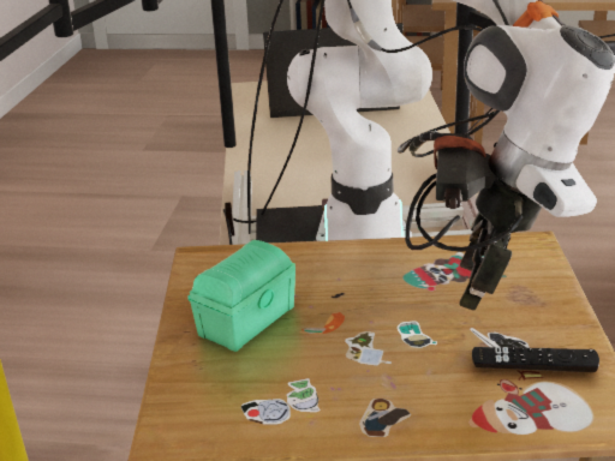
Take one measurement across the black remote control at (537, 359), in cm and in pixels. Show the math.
Actual size ≈ 15.6 cm
Edge pixels: (472, 358), (599, 360)
Size in the image = √((599 − 472)² + (360 − 358)²) = 127 px
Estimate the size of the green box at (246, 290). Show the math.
Actual size ≈ 15.8 cm
Edge pixels: (197, 329), (289, 257)
Size in the image = √((289 − 197)² + (329 − 257)²) = 117 px
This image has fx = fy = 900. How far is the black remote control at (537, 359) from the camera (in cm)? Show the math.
Distance = focal length × actual size ÷ size in the image = 900 × 15.6 ÷ 127 = 110.6 cm
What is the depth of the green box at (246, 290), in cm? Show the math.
Distance = focal length × actual size ÷ size in the image = 900 × 15.8 ÷ 117 = 121.5 cm
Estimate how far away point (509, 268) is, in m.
1.351
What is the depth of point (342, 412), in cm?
108.1
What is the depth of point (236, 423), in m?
1.071
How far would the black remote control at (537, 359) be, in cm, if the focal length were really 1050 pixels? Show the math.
Distance = focal length × actual size ÷ size in the image = 1050 × 15.6 ÷ 127 = 129.0 cm
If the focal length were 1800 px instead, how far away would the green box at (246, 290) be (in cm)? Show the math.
Distance = focal length × actual size ÷ size in the image = 1800 × 15.8 ÷ 117 = 243.1 cm
